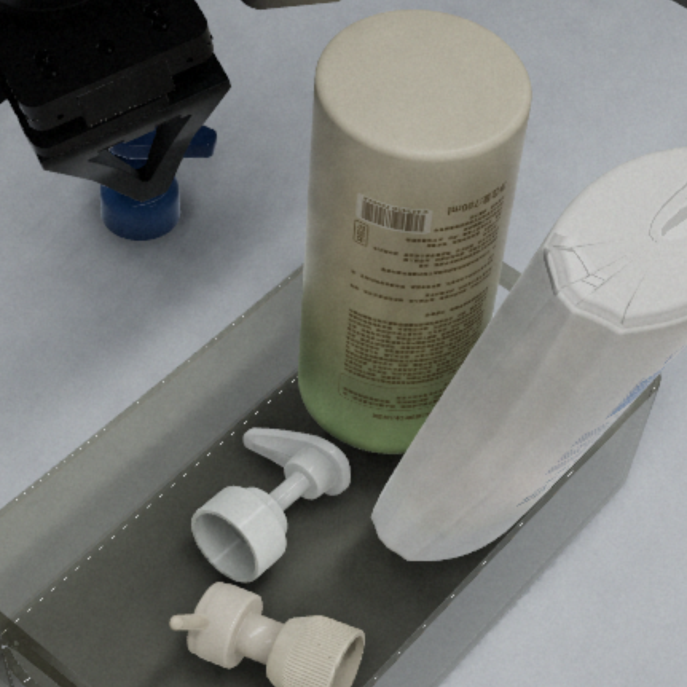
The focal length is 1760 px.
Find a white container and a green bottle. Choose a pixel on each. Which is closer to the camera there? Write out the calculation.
White container: at (563, 308), depth ≈ 54.9 cm
Green bottle: at (421, 85), depth ≈ 62.7 cm
Compare the depths: 54.9 < 62.7
Answer: white container
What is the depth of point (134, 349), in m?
0.79
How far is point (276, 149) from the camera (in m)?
0.88
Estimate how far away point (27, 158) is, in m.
0.86
